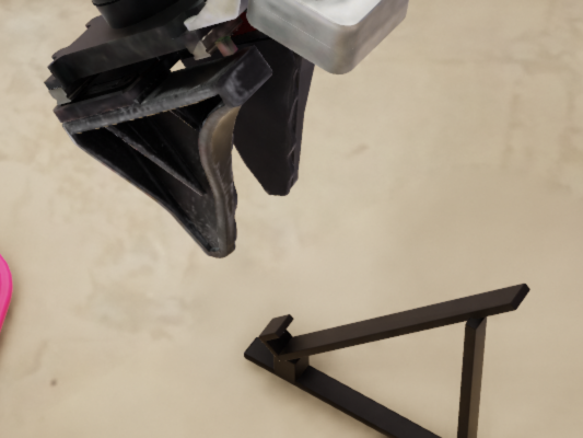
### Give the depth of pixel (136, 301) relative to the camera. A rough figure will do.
1.19 metres

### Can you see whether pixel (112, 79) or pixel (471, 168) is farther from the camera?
pixel (471, 168)

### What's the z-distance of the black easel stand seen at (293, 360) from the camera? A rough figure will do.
1.15 metres

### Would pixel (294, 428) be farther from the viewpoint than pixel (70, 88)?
yes

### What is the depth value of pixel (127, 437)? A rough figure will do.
1.15 metres

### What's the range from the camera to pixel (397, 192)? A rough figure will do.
1.23 metres

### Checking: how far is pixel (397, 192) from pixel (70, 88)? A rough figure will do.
0.27 metres

